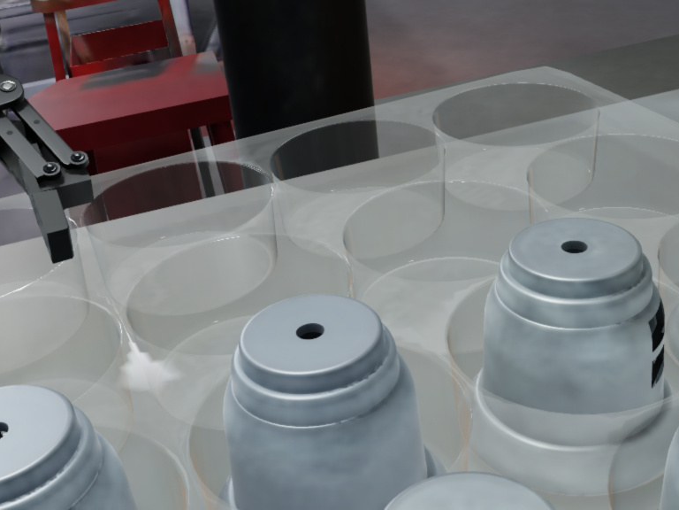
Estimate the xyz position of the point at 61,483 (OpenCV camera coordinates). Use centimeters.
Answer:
(-8.2, 6.7, 28.6)

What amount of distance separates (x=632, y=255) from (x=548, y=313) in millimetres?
39

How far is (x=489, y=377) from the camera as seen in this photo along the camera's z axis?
14.89 inches

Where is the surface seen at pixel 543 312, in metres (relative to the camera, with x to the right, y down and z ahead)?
(0.073, 0.021, 0.345)

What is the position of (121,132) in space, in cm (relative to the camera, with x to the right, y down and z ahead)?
(-39.9, -22.4, 177.5)

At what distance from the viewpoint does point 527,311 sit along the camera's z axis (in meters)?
0.350

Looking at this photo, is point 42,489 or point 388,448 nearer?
point 42,489

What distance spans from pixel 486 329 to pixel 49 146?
0.175 metres

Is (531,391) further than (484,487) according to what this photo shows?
Yes

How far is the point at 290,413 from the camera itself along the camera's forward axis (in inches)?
12.20

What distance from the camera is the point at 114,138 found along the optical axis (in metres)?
1.776

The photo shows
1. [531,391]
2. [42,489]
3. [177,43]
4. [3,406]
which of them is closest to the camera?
[42,489]

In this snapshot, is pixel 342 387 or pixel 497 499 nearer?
pixel 497 499

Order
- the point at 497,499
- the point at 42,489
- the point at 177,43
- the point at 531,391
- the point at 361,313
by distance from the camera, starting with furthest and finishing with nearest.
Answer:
the point at 177,43 → the point at 531,391 → the point at 361,313 → the point at 42,489 → the point at 497,499

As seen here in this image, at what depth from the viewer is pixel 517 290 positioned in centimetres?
35.1

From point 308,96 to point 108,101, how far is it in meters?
1.126

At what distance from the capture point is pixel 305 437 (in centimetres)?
31.0

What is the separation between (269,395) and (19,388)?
8.1cm

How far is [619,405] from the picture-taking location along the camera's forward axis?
35.3 centimetres

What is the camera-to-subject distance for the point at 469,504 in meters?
0.250

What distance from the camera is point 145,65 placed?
202.1 cm

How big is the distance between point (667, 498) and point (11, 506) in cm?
19.5

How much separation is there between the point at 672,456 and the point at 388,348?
9.7 cm
